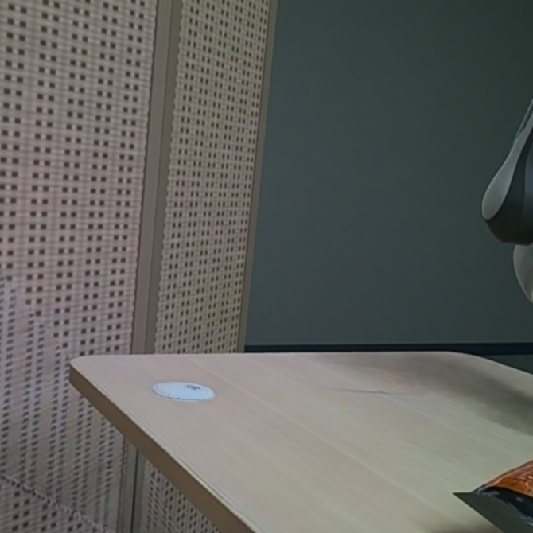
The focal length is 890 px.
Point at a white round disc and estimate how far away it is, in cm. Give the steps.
Position in the image: (183, 390)
Endpoints: (152, 389), (213, 393)
Size in the image = √((213 - 152)² + (393 - 389)²) = 61 px
True size ≈ 7.3 cm
Distance = focal length · true size / size in the image = 890 · 7.3 / 61 = 106.5 cm
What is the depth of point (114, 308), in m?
1.511
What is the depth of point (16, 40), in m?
1.248
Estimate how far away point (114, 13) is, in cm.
139.6
